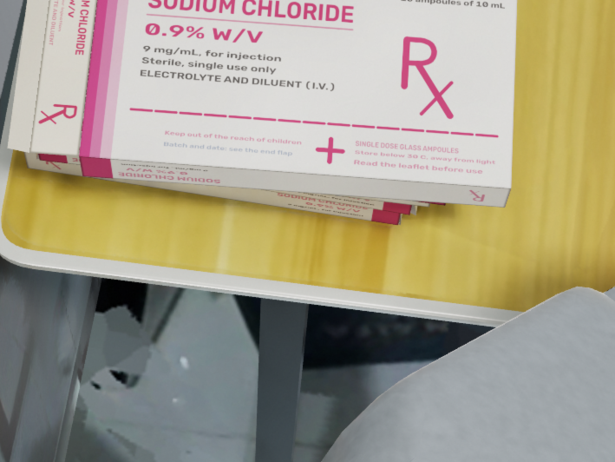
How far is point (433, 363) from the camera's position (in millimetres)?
677

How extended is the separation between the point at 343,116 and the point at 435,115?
4.5 centimetres

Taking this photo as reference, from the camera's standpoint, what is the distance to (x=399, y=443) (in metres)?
0.642

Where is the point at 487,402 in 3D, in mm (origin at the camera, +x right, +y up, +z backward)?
(60, -57, -665)

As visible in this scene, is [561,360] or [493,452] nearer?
[493,452]

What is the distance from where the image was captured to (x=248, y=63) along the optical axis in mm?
987

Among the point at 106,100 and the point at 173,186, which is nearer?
the point at 106,100

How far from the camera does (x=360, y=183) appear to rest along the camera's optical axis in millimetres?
974

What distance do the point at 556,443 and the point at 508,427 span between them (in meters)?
0.018

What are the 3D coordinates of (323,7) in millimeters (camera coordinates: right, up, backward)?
(8, 111, -1000)

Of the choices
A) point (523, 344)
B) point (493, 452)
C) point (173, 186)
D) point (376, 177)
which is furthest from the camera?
point (173, 186)

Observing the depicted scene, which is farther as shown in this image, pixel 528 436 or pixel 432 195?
pixel 432 195

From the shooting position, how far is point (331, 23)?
3.271 ft

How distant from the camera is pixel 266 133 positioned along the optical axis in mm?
974

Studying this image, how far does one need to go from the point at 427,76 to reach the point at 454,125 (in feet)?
0.095

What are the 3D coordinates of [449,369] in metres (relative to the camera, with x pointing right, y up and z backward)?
(0.048, -0.046, -0.673)

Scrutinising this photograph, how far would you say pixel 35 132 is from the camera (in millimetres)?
970

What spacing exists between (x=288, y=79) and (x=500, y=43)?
10.7cm

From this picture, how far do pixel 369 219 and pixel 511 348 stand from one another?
421 millimetres

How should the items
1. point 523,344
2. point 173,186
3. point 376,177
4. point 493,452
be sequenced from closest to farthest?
point 493,452 < point 523,344 < point 376,177 < point 173,186

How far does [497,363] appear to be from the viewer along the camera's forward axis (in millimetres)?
684

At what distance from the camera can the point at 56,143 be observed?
3.177 feet
